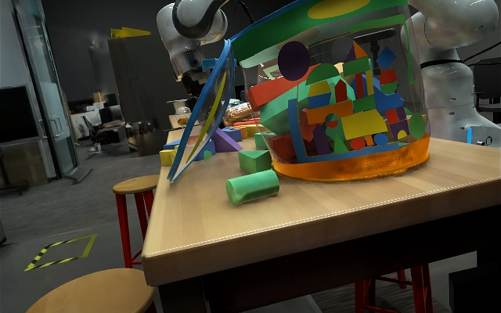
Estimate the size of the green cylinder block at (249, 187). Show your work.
Actual size ≈ 7.9 cm
Edge pixels: (227, 193), (278, 180)
Size in pixels = √((278 − 227)² + (193 − 180)²) = 53 px
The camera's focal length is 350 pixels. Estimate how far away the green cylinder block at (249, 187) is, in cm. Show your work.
Distance from the camera = focal length × actual size / size in pixels = 350 × 7.9 / 53 = 52.2 cm
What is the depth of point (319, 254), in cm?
44.9
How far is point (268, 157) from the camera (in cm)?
68.5
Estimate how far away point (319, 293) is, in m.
1.945
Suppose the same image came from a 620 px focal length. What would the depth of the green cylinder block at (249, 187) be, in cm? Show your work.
Distance from the camera = focal length × actual size / size in pixels = 620 × 7.9 / 53 = 92.4 cm
